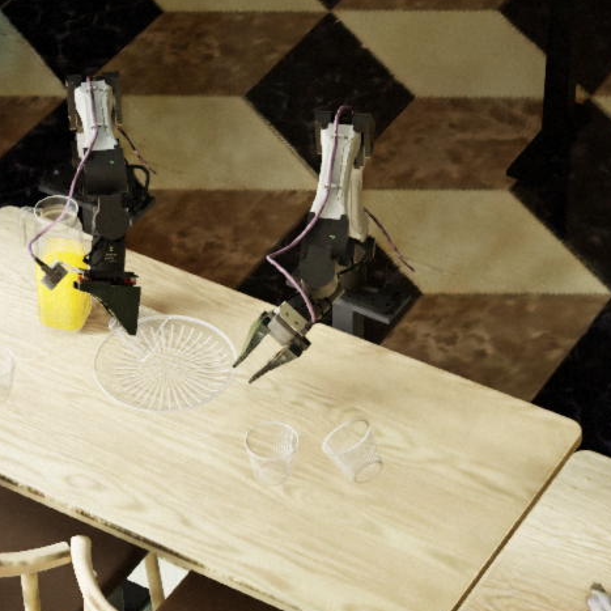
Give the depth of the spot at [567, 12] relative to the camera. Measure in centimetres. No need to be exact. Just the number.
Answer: 591
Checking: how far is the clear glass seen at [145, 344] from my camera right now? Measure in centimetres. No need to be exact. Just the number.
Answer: 425
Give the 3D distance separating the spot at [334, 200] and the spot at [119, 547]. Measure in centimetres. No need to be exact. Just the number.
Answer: 78
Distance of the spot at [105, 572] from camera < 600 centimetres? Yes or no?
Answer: yes
